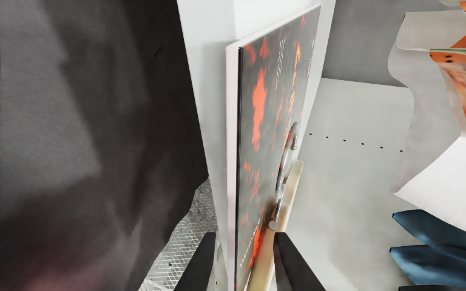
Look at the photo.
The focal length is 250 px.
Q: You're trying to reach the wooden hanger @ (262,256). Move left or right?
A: right
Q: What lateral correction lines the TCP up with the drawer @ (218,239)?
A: left: 2.5 cm
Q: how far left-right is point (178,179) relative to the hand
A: left: 6.7 cm
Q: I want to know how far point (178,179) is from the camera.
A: 27.9 cm
